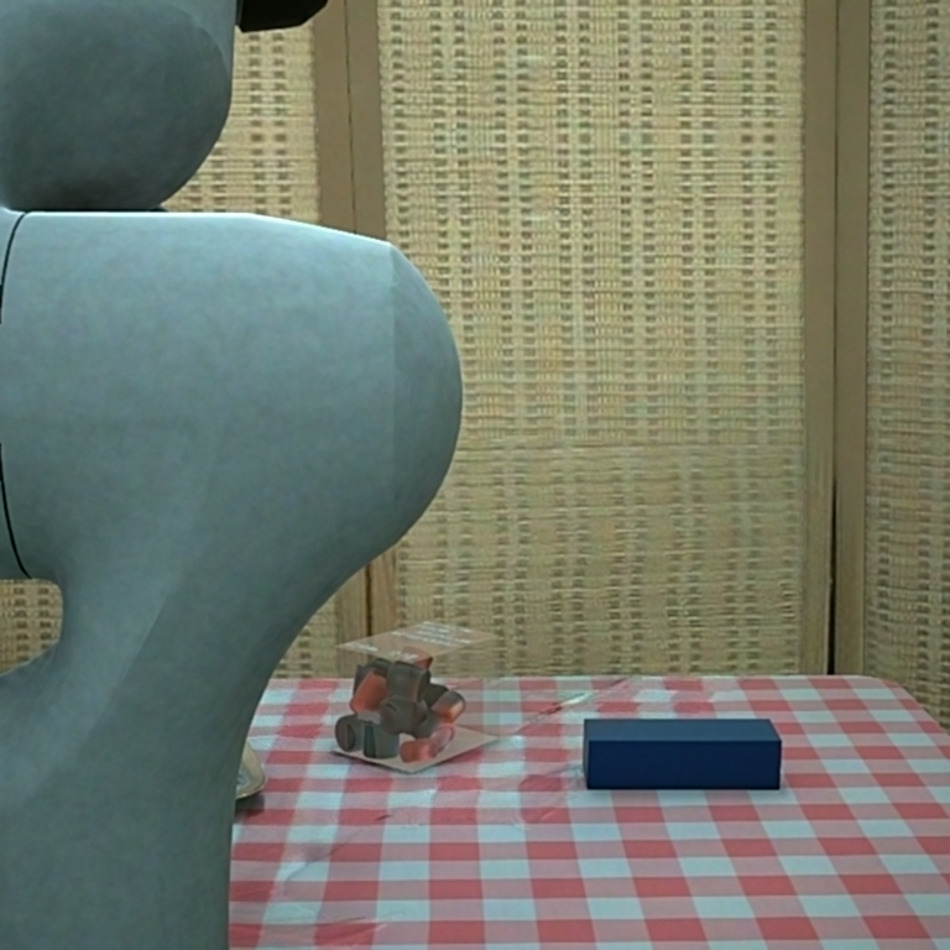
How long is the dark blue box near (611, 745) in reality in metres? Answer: 0.133
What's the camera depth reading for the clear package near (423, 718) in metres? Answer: 1.202
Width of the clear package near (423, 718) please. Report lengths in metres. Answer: 0.124
